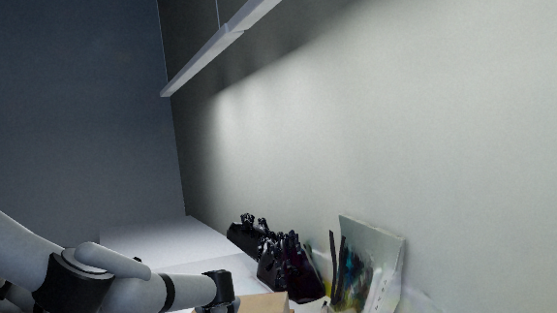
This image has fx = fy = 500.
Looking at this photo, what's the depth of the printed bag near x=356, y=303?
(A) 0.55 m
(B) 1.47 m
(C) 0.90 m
(B) 1.47 m
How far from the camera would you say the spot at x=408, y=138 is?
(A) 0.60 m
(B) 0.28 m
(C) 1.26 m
(C) 1.26 m
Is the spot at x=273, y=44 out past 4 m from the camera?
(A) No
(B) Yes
(A) No
